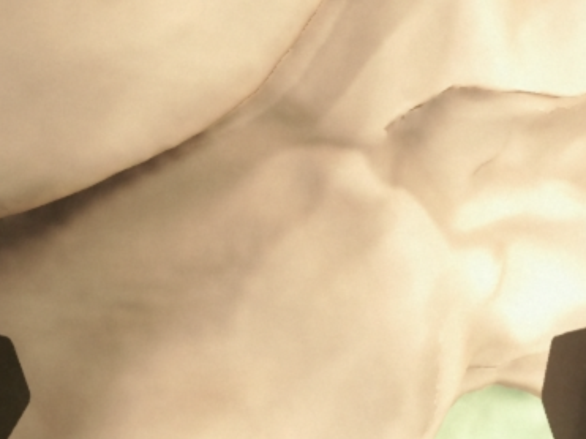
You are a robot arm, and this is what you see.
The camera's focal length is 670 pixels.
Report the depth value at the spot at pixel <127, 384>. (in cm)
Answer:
14.5 centimetres.
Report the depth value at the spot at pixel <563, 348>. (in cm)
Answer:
8.3 centimetres.
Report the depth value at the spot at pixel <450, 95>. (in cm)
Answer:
16.1 centimetres.
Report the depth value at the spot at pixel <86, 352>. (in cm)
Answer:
14.0 centimetres.
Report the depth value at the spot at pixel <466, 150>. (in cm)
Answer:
16.2 centimetres.
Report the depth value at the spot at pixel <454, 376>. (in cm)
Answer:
14.8 centimetres.
